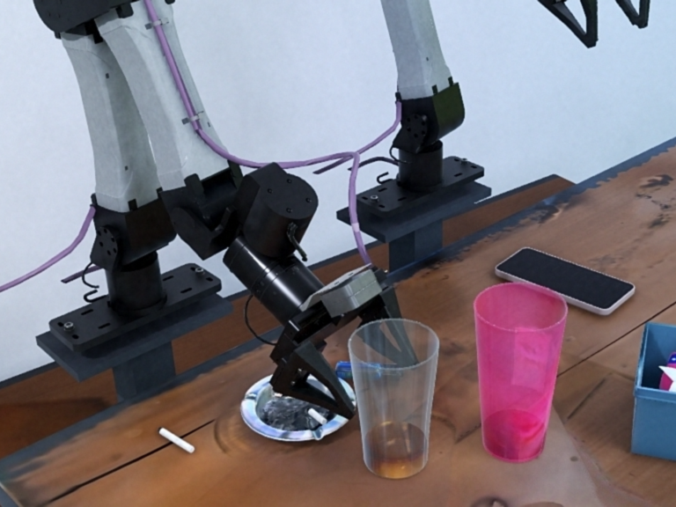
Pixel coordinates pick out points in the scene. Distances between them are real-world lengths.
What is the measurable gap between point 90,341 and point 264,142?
0.814 m

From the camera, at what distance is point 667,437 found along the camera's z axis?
1.003m

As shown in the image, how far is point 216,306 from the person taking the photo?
128.2 centimetres

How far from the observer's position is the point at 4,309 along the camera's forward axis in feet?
5.543

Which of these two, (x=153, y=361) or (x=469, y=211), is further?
(x=469, y=211)

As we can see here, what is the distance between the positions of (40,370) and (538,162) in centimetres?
128.9

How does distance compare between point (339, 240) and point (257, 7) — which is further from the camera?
point (339, 240)

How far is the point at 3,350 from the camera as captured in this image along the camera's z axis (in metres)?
1.715

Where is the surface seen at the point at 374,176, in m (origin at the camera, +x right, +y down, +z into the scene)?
(0.074, -0.156, 2.137)

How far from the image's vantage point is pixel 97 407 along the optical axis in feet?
5.337

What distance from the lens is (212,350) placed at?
68.77 inches

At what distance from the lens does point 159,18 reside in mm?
1013

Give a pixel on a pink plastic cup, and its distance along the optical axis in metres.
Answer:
(514, 334), 0.937 metres

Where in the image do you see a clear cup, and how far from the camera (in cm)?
[394,412], 96.1 cm

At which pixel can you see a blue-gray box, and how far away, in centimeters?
(657, 420), 99.6 centimeters

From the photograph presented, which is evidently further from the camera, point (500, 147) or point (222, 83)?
point (500, 147)

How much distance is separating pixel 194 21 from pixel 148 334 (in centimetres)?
68.5

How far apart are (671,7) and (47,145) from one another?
5.486 ft

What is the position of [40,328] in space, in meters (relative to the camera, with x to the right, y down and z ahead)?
(-0.490, 0.124, 1.747)

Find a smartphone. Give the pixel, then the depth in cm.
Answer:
(597, 300), 125.3 cm

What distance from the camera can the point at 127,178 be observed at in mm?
1121
